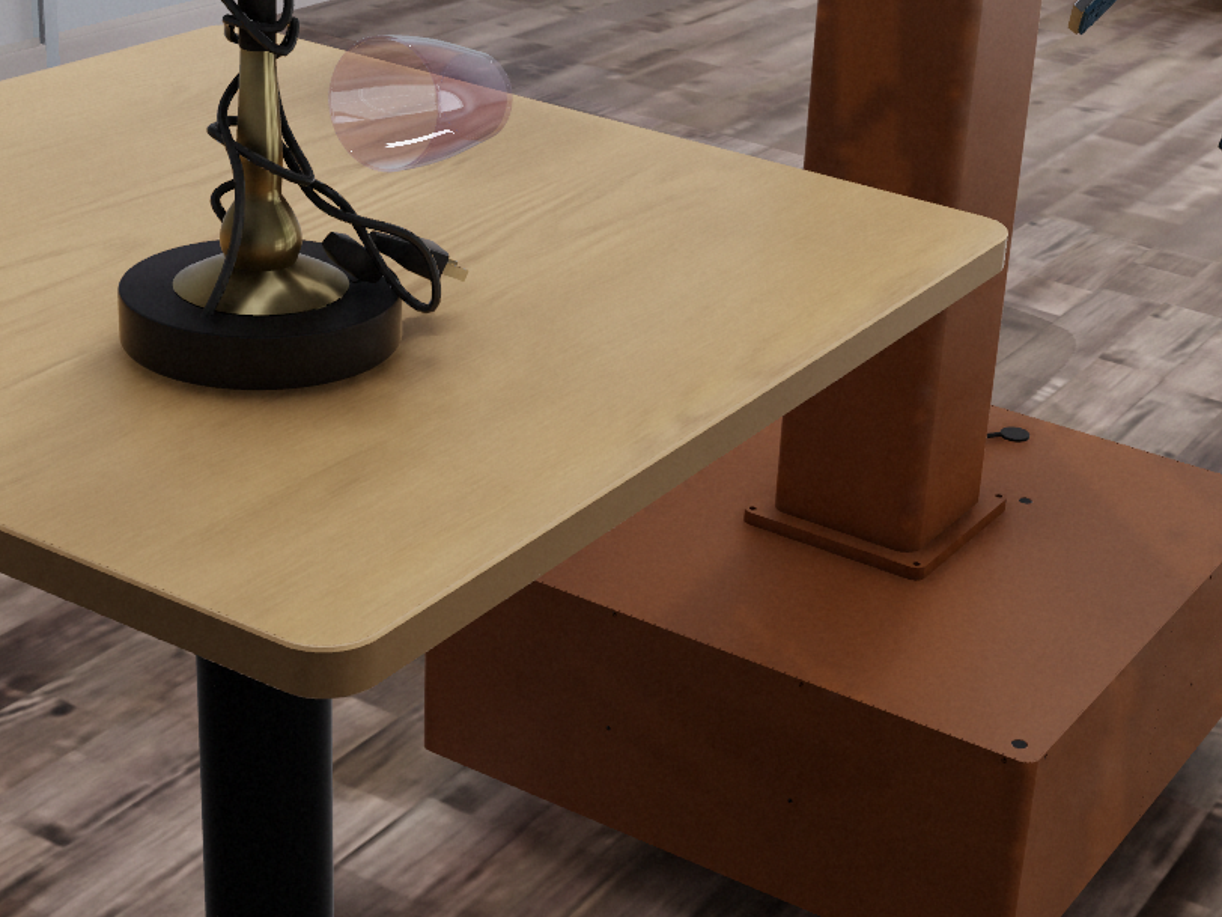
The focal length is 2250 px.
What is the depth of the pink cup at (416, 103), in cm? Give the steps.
Actual size ≈ 10.9 cm
Endpoints: (328, 103), (511, 103)
Size in the image = 511 - 328 = 183 px
Depth = focal length · actual size / size in the image = 2250 · 10.9 / 183 = 134.0 cm
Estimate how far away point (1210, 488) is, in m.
2.074
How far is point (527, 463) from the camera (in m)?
0.972
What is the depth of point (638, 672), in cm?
179.1
